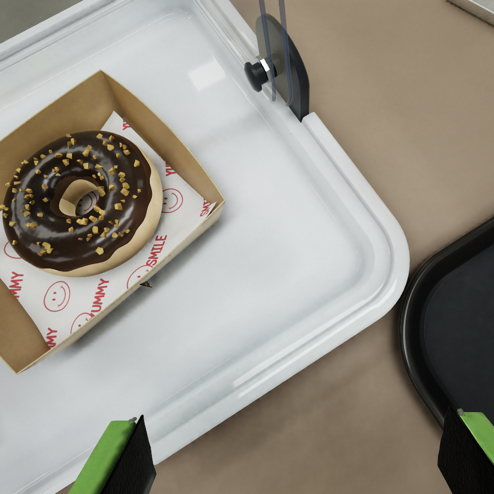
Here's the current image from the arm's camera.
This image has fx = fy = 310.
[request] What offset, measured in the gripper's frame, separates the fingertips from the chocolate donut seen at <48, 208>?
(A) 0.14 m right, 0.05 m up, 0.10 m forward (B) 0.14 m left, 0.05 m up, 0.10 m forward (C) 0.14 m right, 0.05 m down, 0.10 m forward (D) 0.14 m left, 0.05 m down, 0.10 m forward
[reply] B
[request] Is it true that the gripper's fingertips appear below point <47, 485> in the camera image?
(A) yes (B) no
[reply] B
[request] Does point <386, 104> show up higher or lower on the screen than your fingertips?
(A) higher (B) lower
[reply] A
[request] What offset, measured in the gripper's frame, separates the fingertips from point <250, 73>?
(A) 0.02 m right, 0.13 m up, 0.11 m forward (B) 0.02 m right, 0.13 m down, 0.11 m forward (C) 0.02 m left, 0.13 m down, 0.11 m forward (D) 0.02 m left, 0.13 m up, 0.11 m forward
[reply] D
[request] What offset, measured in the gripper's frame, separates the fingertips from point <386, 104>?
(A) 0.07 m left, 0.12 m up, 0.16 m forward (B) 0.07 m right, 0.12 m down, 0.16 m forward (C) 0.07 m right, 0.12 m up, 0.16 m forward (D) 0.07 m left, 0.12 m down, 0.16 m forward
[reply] C
